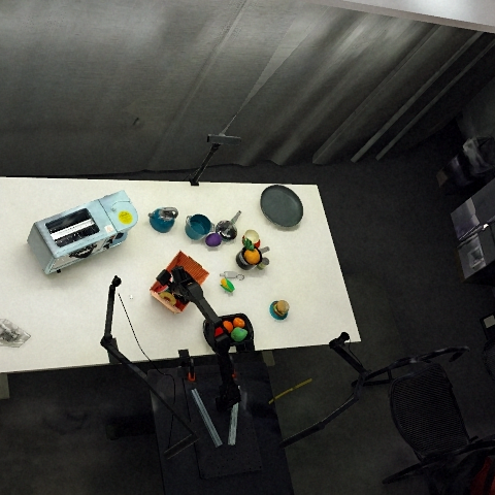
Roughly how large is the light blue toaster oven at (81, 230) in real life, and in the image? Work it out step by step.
Actual size: about 48.0 cm
Opposite edges: (33, 251), (134, 209)
Apparent size = sqrt((134 - 33)^2 + (251 - 209)^2) = 109 px
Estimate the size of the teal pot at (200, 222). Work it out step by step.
Actual size: about 14.3 cm
Opposite edges: (184, 226), (214, 226)
Apparent size = 214 - 184 = 30 px
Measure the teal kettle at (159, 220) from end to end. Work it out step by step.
Actual size: about 12.0 cm
Opposite edges: (149, 220), (175, 220)
Apparent size = 175 - 149 = 26 px
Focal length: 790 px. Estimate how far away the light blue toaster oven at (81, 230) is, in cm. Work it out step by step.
Depth = focal length * actual size / apparent size = 790 * 48.0 / 109 = 347.9 cm
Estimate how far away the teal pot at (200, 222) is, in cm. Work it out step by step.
Depth = focal length * actual size / apparent size = 790 * 14.3 / 30 = 376.6 cm
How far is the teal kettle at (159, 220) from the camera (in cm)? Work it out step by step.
Depth = focal length * actual size / apparent size = 790 * 12.0 / 26 = 364.6 cm
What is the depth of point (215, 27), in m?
3.664
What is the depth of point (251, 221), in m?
4.052
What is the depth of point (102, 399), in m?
4.108
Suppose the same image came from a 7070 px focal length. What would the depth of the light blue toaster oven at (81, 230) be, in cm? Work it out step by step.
Depth = focal length * actual size / apparent size = 7070 * 48.0 / 109 = 3113.4 cm
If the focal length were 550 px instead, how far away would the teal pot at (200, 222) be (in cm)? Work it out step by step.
Depth = focal length * actual size / apparent size = 550 * 14.3 / 30 = 262.2 cm
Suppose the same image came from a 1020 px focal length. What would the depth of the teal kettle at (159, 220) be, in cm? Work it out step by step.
Depth = focal length * actual size / apparent size = 1020 * 12.0 / 26 = 470.8 cm
